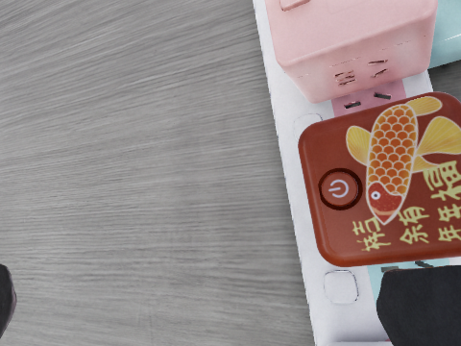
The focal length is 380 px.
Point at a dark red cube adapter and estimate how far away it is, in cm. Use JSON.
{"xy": [391, 184], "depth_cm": 13.4}
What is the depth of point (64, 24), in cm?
36.4
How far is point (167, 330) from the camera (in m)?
0.271
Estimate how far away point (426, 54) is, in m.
0.166
